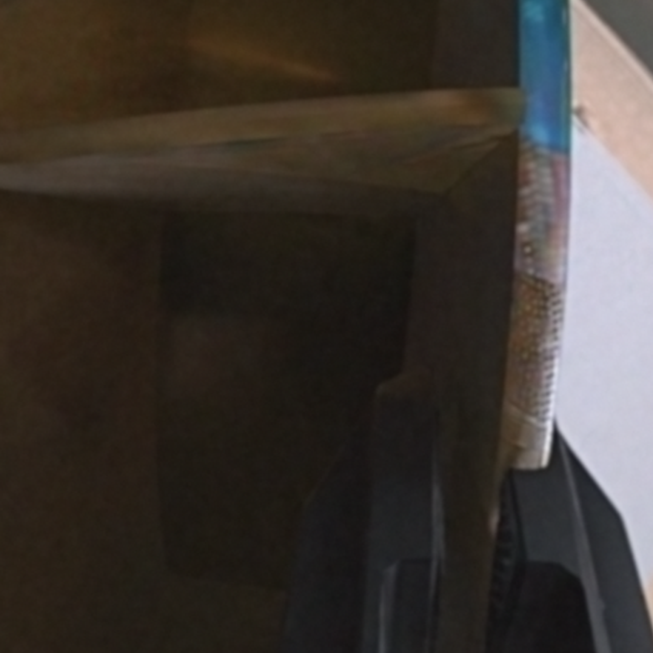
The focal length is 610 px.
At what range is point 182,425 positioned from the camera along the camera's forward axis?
23.1 cm

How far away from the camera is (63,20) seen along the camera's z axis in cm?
13.1

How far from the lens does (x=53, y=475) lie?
15.0cm

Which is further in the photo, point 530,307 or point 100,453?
point 100,453

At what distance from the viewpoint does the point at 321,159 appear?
8.2 centimetres

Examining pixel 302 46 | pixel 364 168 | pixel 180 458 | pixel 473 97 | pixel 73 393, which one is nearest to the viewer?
pixel 473 97

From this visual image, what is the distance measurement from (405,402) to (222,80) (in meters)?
0.181

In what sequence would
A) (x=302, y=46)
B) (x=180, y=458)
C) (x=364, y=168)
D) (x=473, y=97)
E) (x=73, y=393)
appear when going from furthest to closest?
(x=180, y=458) → (x=302, y=46) → (x=73, y=393) → (x=364, y=168) → (x=473, y=97)

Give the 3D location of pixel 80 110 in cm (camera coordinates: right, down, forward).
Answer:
(-6.7, -5.8, 15.0)

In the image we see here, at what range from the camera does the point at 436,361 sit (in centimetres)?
12.6

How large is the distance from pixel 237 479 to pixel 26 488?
0.104 meters

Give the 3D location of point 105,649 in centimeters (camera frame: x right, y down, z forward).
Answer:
(-7.6, 10.3, 17.4)

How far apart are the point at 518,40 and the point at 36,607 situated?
159 mm

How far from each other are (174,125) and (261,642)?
0.186 m

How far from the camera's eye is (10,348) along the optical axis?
0.129 metres

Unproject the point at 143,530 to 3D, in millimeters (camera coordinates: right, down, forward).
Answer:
(-71, 75, 217)

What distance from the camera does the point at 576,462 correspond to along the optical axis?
0.237 ft

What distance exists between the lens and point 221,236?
0.222 m

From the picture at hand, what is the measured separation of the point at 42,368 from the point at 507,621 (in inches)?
5.03

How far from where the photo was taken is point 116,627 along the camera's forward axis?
18.5 centimetres

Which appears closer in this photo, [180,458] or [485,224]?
[485,224]

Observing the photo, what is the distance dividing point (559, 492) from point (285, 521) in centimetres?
18.4

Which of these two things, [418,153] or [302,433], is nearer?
[418,153]
